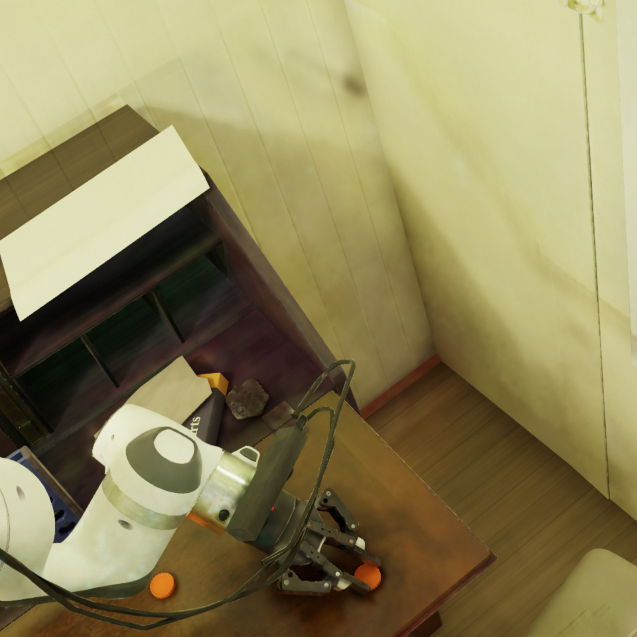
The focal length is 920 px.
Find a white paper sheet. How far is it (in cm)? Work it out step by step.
Pixel: (97, 224)
Endpoints: (7, 282), (192, 157)
Span in pixels = √((192 - 7)² + (282 - 157)²) = 223 px
Physical span ≈ 30.5 cm
Depth = focal length · physical span / span in pixels = 920 · 30.5 / 223 = 125.8 cm
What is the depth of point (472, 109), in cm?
147.4
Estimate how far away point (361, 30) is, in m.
1.62
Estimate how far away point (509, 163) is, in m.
1.48
